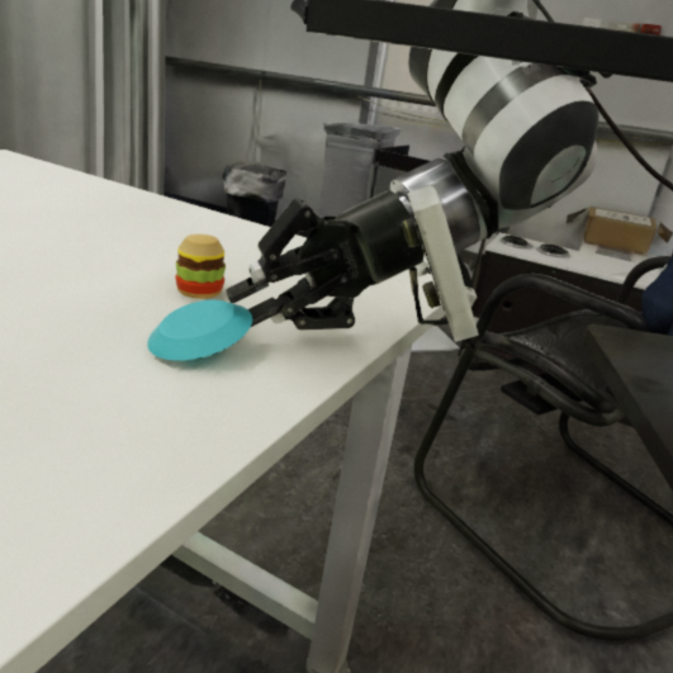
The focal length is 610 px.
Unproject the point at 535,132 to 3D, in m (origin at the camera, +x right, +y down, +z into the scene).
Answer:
(0.146, -0.150, 0.450)

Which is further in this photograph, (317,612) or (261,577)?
(261,577)

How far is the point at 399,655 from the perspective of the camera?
1217 millimetres

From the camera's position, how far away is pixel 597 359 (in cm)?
65.0

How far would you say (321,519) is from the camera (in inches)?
60.13

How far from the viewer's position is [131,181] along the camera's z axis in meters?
2.313

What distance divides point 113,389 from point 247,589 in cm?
71.9

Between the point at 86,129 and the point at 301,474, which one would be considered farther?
the point at 86,129

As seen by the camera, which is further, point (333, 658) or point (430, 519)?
point (430, 519)

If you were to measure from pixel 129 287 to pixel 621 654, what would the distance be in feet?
4.122

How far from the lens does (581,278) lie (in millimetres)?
2169

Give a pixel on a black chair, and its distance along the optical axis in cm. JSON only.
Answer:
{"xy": [538, 396], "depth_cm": 139.3}

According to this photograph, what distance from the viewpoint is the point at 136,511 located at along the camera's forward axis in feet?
1.185

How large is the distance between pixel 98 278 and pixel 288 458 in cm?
114.4

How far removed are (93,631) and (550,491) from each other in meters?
1.229

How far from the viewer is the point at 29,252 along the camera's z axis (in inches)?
27.75

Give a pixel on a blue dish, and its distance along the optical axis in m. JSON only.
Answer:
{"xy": [204, 330], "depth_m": 0.522}

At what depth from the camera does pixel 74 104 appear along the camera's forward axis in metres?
1.992

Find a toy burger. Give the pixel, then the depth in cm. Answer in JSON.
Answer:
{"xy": [208, 254], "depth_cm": 63.1}

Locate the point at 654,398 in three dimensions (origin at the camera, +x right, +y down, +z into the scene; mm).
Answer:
(285, 55, 556)
